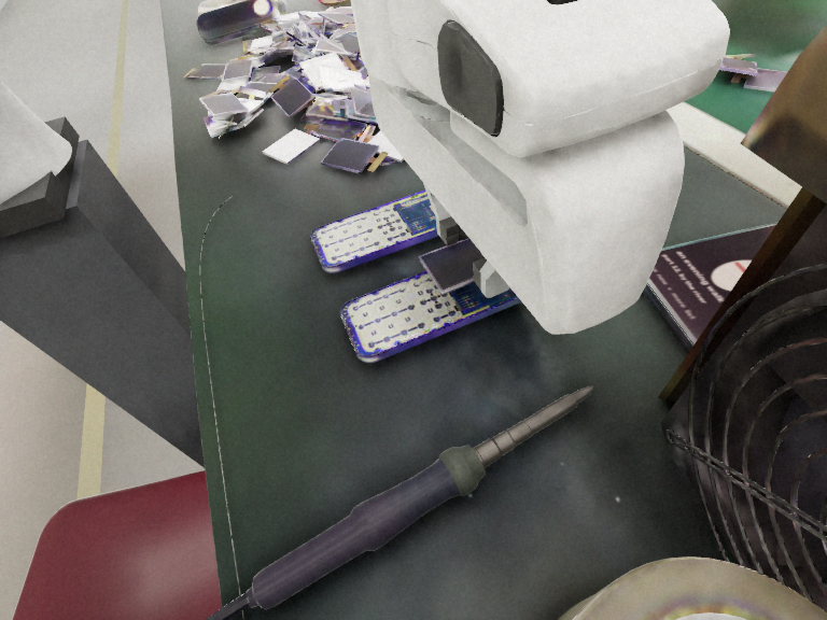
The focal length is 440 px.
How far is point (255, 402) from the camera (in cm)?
25.4
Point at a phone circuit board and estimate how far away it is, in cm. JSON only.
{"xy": [386, 224], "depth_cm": 32.8}
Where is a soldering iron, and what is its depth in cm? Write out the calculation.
Pixel: (362, 537)
Edges: (248, 601), (594, 386)
Size in the image = sqrt((594 - 248)**2 + (601 - 386)**2) = 407 px
True size ~ 18.2 cm
Depth = focal length * true size / size in the image = 440 * 18.2 / 407 = 19.7 cm
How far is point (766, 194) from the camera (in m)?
0.314
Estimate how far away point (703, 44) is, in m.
0.110
